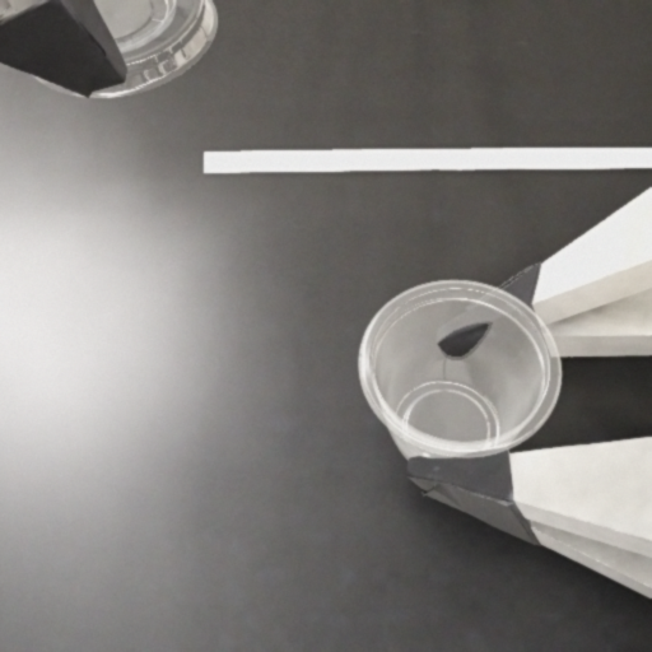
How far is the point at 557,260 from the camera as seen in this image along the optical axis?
18.2 cm

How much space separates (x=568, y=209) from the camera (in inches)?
9.38

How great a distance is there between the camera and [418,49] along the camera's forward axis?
0.280 meters

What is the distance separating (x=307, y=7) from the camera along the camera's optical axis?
0.969 ft

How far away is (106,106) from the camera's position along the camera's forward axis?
0.895 ft

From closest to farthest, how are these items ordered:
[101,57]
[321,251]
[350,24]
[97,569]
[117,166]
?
[101,57] < [97,569] < [321,251] < [117,166] < [350,24]

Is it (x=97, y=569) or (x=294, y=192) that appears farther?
(x=294, y=192)

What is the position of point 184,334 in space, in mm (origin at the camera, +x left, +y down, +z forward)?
(40, 2, 222)

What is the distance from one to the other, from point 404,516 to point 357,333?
5.3 centimetres

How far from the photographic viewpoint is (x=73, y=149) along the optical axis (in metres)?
0.263

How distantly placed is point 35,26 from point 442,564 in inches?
5.65

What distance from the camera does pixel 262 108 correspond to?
26.8cm

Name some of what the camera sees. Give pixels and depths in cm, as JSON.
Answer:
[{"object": "clear plastic cup", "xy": [401, 389], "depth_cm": 20.3}]

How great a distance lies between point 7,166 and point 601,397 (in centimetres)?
19.8

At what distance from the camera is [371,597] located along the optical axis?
0.182 m

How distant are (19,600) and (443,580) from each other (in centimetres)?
9.9

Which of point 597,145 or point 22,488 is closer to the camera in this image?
point 22,488

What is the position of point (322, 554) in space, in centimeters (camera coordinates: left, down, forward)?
(0.1, 5.4, 18.7)
